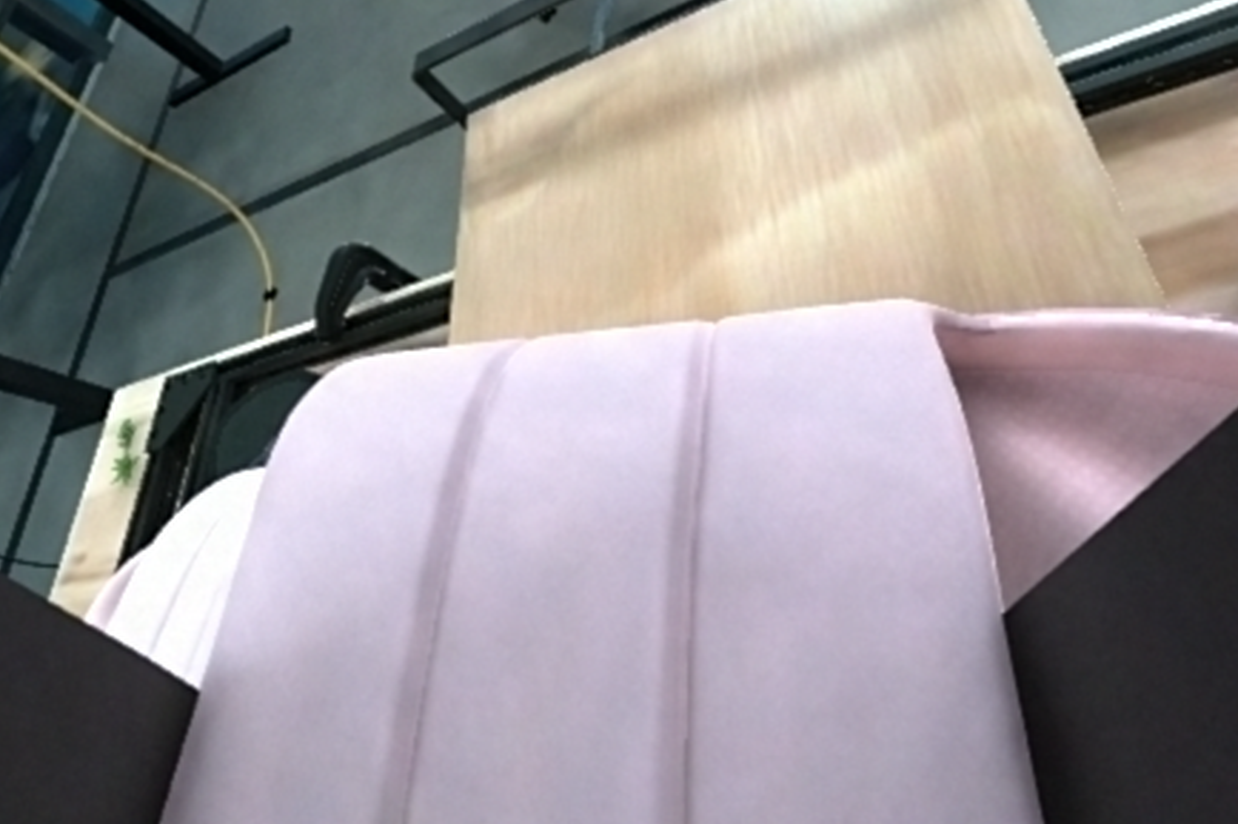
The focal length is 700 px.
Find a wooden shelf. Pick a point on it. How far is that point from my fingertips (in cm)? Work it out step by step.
Where the fingertips would meet: at (555, 759), depth ~ 7.2 cm
Wooden shelf: at (751, 106), depth ~ 22.1 cm
Forward = object depth - fingertip depth = 22.1 - 7.2 = 14.9 cm
Right of the fingertips ~ 4.4 cm
Down from the fingertips ~ -11.7 cm
Distance = sqrt(forward**2 + right**2 + down**2) = sqrt(14.9**2 + 4.4**2 + (-11.7)**2) = 19.4 cm
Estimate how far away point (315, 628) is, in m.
0.07
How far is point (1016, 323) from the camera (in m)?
0.08
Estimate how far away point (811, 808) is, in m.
0.05
